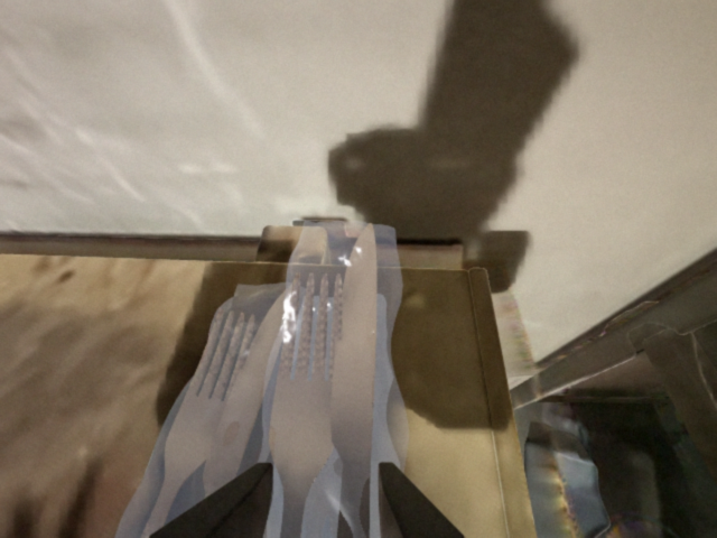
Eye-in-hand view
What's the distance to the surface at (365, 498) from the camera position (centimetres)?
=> around 8.4 centimetres
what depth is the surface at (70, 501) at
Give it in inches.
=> around 4.6 inches
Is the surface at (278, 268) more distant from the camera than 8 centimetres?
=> yep
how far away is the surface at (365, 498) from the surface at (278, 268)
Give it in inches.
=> around 4.6 inches
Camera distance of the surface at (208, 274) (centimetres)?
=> around 16.8 centimetres
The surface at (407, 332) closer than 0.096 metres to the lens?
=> nope
